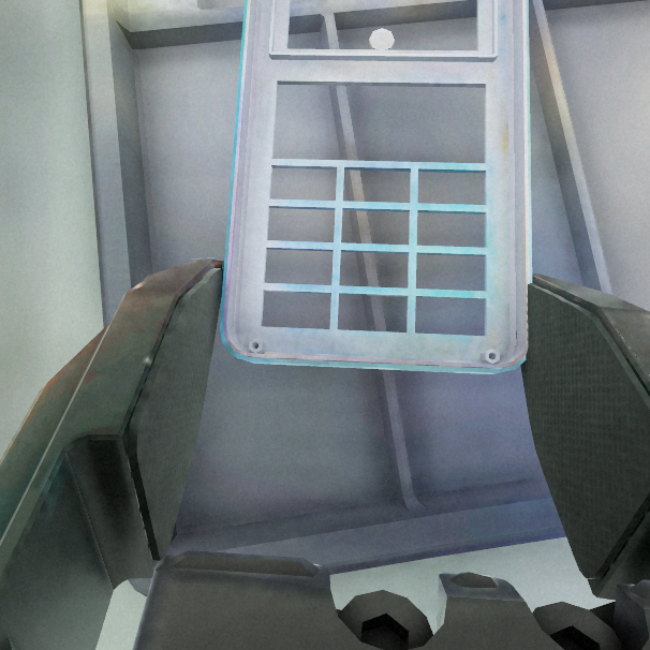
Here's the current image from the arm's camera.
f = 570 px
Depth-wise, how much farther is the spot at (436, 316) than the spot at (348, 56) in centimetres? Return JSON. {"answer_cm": 4.6}
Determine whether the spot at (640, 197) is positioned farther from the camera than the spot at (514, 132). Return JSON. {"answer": true}
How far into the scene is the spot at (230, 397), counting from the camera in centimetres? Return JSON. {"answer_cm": 15.5}
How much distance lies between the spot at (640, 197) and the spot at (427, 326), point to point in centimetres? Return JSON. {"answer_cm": 7.4}
